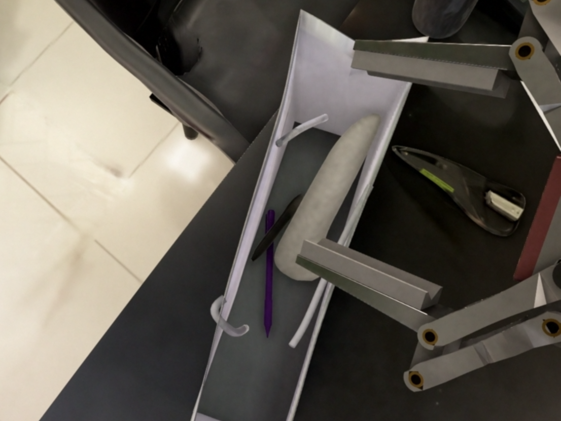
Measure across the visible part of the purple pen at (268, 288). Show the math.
Actual size ≈ 10.0 cm
Endpoints: (267, 337), (270, 245)
Size in the image = √((270 − 267)² + (337 − 245)²) = 92 px
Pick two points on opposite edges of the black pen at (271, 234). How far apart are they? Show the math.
Actual size ≈ 9.6 cm
Endpoints: (252, 261), (302, 194)
Size in the image = √((302 − 252)² + (261 − 194)²) = 84 px
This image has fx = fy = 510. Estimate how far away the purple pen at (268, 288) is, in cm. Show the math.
Distance = focal length × actual size ÷ size in the image = 510 × 10.0 ÷ 92 = 55.4 cm
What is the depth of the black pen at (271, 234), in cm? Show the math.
Distance = focal length × actual size ÷ size in the image = 510 × 9.6 ÷ 84 = 58.3 cm
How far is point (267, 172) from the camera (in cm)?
44.0
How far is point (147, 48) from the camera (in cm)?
104.6
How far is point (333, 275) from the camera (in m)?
0.23
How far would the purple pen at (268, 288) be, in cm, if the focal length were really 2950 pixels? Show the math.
Distance = focal length × actual size ÷ size in the image = 2950 × 10.0 ÷ 92 = 320.7 cm
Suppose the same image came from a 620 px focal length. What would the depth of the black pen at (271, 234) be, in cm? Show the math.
Distance = focal length × actual size ÷ size in the image = 620 × 9.6 ÷ 84 = 70.9 cm
